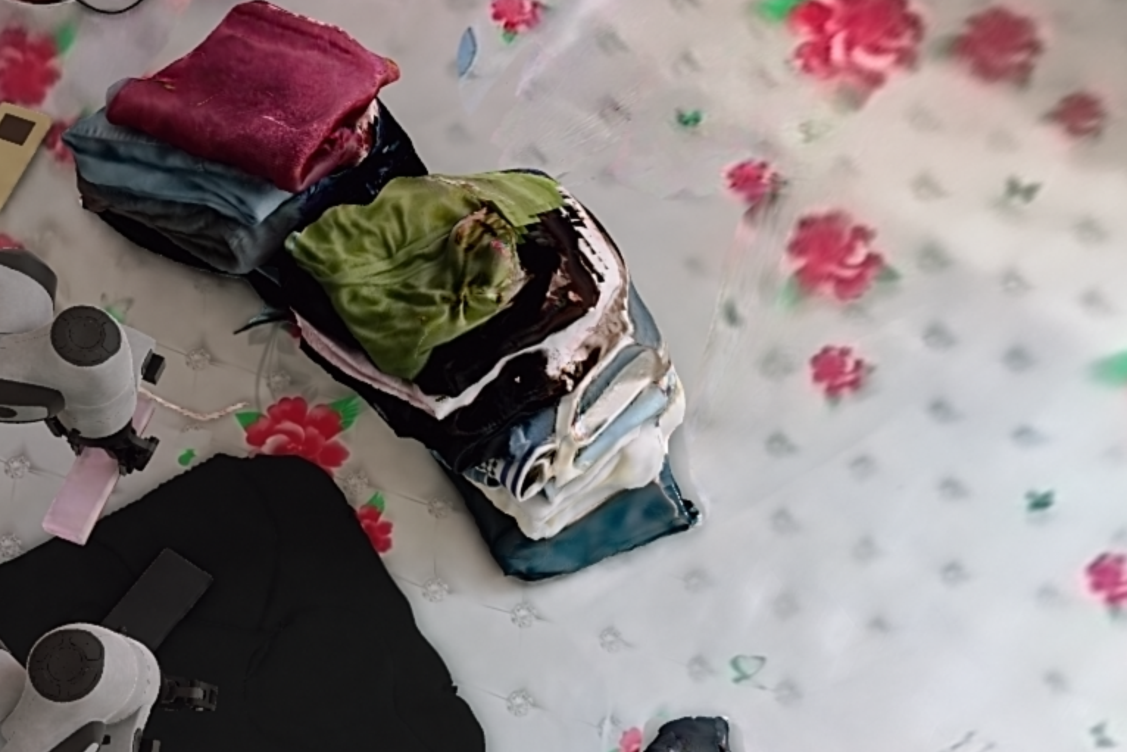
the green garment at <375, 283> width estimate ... 31 centimeters
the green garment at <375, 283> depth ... 280 centimeters
